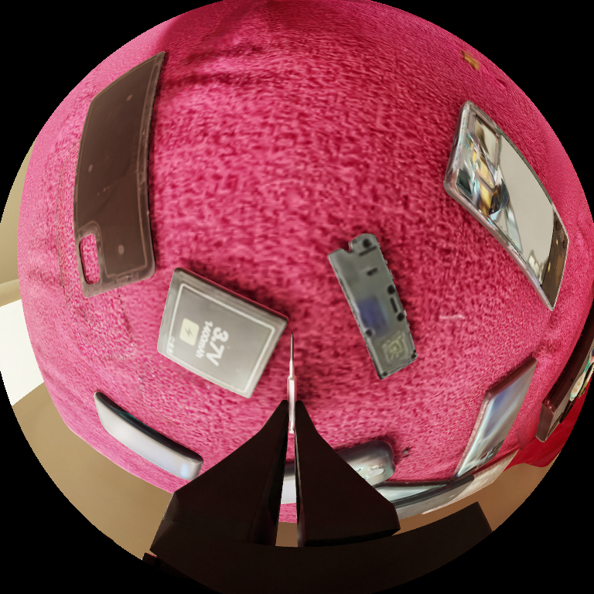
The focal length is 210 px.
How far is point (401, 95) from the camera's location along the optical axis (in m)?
0.061

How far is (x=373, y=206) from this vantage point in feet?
0.258

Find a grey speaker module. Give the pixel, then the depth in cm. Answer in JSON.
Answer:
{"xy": [364, 271], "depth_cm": 7.9}

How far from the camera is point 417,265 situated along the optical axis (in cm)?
8.4

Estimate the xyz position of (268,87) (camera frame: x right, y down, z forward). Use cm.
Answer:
(-1.3, -9.7, 6.2)

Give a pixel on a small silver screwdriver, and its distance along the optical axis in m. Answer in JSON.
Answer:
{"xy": [292, 401], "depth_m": 0.092}

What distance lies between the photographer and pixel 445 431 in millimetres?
111

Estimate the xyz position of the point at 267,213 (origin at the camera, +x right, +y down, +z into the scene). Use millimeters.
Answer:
(-12, -33, 79)

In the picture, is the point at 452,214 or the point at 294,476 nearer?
the point at 452,214

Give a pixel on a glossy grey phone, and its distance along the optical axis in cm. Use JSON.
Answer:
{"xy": [489, 432], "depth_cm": 10.5}

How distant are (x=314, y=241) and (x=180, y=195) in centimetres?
6.4

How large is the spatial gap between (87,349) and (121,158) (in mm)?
135

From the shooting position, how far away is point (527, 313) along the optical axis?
8.8 cm

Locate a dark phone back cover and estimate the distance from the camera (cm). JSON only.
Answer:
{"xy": [110, 197], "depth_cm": 7.2}

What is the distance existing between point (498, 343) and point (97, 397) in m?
0.305

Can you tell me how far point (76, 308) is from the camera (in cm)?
9.1

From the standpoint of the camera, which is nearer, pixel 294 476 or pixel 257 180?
pixel 257 180

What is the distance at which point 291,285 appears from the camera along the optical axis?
8.5 cm

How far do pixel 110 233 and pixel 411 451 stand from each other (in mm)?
244

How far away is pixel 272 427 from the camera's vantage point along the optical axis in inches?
2.61
